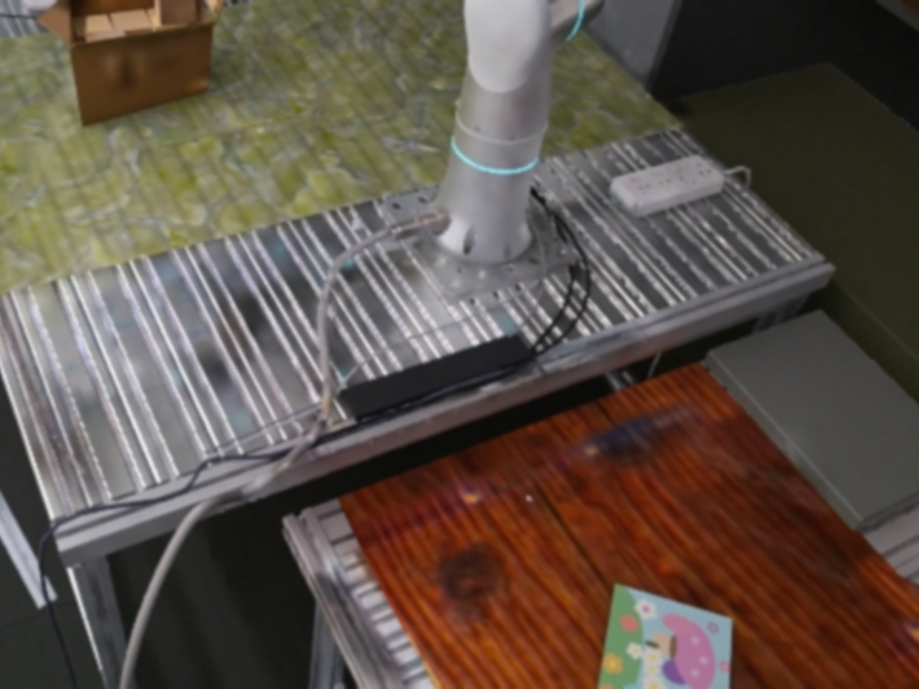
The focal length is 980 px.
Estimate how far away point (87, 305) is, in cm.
132.5
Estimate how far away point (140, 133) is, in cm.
158.1
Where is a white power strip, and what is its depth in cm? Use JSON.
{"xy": [703, 177], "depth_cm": 161.8}
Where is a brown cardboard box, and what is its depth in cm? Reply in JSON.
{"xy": [110, 75], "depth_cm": 153.1}
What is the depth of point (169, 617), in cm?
183.2
